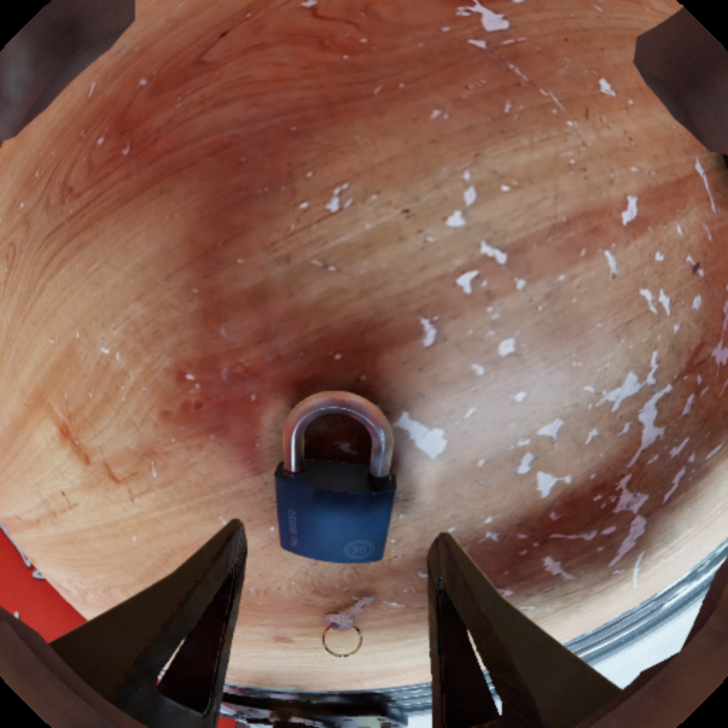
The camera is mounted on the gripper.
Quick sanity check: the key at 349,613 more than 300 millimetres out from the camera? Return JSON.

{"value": false}

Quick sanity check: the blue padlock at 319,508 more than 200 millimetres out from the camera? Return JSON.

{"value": false}

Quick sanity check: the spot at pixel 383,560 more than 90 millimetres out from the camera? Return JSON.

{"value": true}

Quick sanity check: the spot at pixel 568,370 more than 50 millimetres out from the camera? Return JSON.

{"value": true}

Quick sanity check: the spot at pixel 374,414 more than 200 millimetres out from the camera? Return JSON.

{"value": false}

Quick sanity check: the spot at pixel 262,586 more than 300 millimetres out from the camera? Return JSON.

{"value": false}

